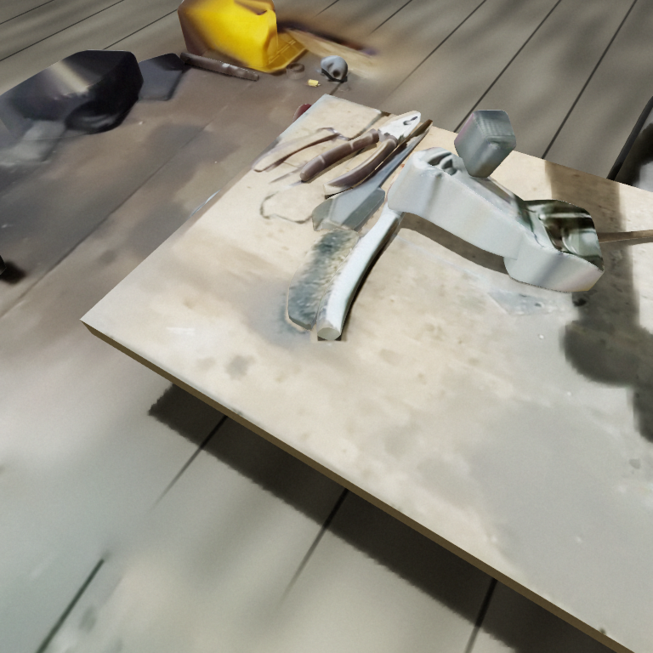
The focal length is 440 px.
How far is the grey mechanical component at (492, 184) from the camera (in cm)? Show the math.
Actual size ≈ 18.5 cm
Endpoints: (426, 148), (599, 244)
Size in pixels = √((599 - 426)² + (244 - 148)²) = 198 px
Distance = focal length × actual size / size in pixels = 440 × 18.5 / 198 = 41.1 cm
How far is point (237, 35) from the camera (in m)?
1.08
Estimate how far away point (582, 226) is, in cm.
41.9
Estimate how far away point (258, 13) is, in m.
1.06
